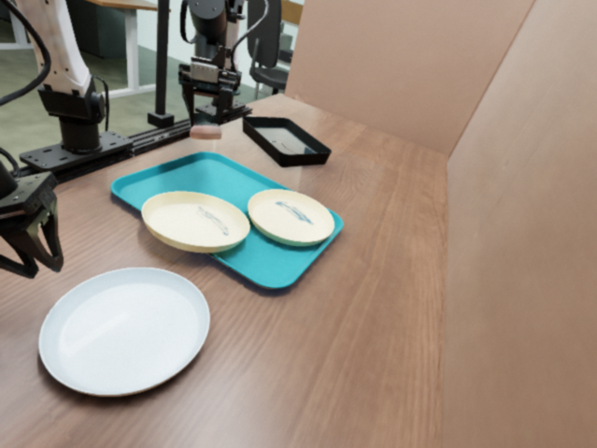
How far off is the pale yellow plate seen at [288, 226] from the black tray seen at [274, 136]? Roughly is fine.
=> 19 in
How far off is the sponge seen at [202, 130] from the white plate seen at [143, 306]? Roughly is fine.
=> 12 in
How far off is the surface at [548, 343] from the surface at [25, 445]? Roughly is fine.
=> 19 in
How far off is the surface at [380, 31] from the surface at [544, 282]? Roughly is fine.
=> 49 in
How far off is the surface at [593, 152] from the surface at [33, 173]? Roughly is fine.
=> 33 in
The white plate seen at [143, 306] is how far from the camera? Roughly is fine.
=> 18 in
